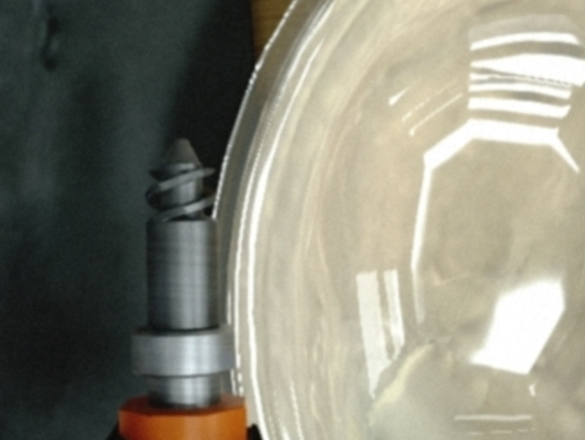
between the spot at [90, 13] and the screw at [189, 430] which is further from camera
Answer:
The spot at [90, 13] is further away.
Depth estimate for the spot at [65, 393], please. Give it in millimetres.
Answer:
I'd estimate 260 millimetres.
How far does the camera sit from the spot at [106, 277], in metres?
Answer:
Maybe 0.258 metres.
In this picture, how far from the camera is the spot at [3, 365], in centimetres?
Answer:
About 25.9 centimetres from the camera.
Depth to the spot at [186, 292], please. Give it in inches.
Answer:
Around 5.4 inches.
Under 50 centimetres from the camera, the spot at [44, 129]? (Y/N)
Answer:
Y
